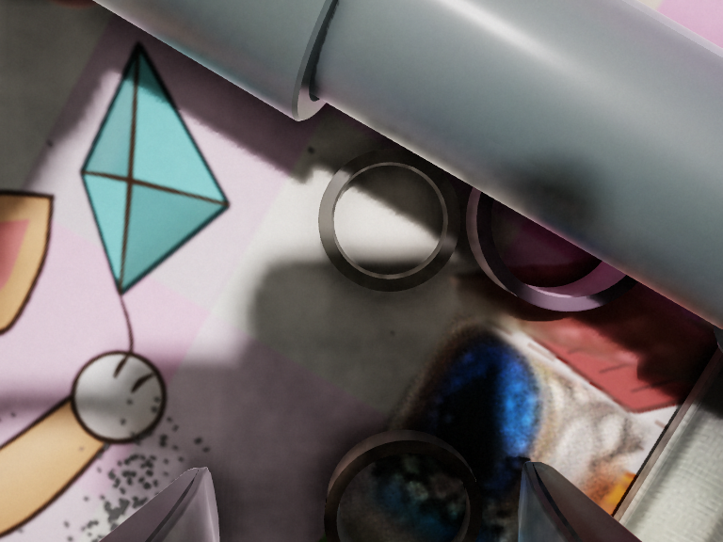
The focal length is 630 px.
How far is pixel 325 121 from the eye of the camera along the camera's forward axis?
0.099m

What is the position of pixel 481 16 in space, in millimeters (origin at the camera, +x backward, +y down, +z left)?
(-61, -25, -12)

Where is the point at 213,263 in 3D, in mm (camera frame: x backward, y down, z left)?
(-101, -1, 24)

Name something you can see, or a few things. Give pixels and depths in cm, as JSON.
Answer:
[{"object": "dark ring", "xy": [470, 528], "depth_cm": 10.2}]

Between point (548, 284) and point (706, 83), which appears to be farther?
point (548, 284)

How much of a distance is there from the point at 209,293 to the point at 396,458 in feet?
0.135

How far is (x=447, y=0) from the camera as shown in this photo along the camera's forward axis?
0.061 meters

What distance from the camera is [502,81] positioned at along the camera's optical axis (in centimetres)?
6.2

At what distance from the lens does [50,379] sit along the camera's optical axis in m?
0.103

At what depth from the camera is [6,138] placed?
0.099 meters

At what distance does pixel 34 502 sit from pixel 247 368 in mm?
43

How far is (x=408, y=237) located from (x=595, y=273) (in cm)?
3.0

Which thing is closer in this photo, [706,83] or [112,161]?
[706,83]

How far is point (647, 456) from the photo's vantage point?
10.4 centimetres

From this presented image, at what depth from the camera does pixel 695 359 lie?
0.335ft

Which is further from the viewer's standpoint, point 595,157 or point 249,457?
point 249,457

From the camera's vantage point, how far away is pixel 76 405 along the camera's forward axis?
0.104 m

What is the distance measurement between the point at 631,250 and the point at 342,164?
47 millimetres
